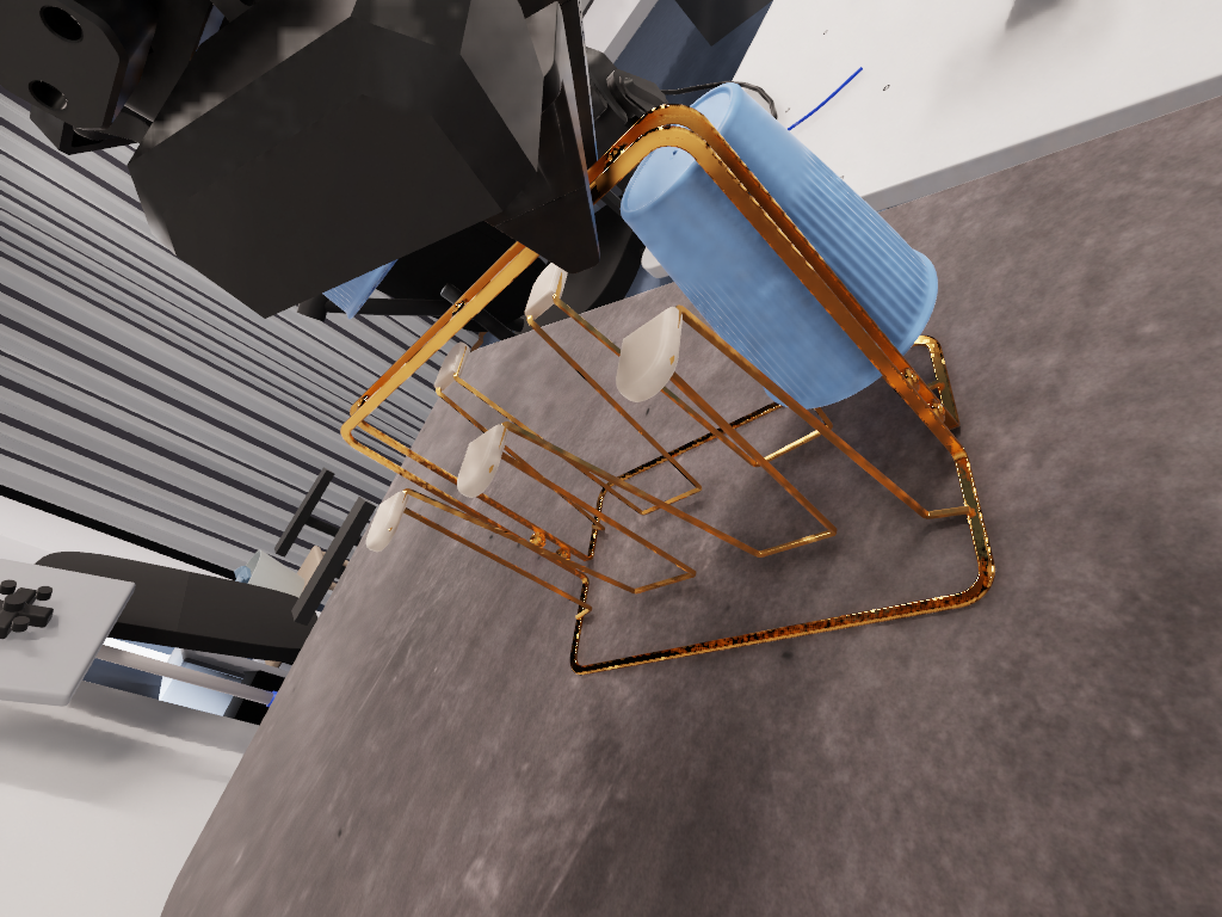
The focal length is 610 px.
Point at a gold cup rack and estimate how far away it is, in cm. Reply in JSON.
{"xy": [659, 362], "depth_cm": 16.3}
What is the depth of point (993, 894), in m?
0.175
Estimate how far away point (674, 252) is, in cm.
22.2
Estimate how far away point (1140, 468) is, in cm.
19.9
